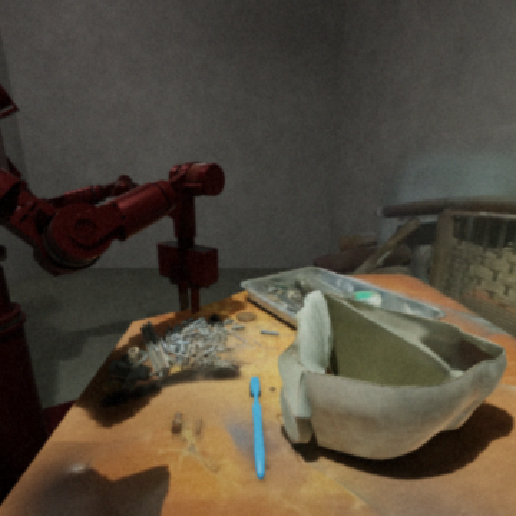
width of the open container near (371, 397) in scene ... 26.7 centimeters
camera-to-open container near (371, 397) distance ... 34.9 centimeters
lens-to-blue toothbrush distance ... 50.5 centimeters
